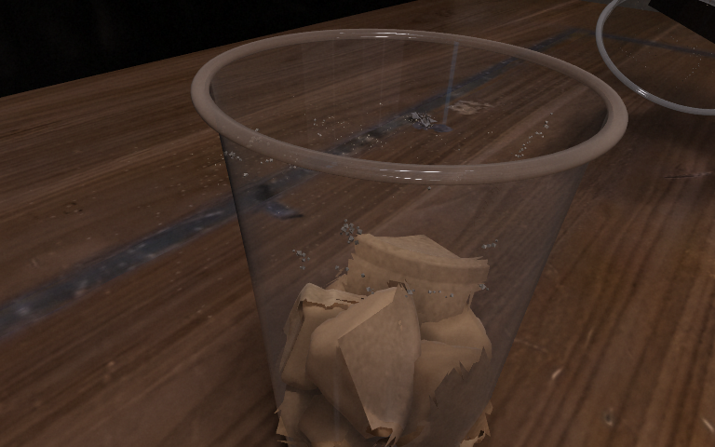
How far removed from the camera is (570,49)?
0.646 meters

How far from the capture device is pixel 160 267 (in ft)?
0.872

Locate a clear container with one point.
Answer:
(447, 145)

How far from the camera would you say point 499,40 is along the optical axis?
0.670 meters

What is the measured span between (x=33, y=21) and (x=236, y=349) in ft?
1.257

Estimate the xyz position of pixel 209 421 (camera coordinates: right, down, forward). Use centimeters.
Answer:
(-5.2, 6.9, 19.3)

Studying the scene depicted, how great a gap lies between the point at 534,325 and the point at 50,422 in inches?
7.50

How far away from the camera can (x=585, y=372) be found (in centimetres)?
22.0

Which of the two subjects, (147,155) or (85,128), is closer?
(147,155)

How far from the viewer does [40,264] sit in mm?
264

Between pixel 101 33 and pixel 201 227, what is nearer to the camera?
pixel 201 227

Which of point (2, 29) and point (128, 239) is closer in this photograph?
point (128, 239)

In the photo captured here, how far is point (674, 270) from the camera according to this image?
0.920 ft

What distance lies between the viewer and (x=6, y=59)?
0.446 meters

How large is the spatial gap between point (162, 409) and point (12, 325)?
0.083 meters

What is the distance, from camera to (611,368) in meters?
0.222

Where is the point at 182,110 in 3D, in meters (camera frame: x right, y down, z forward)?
(-0.137, -0.089, 0.438)

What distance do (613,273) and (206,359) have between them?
0.198 meters
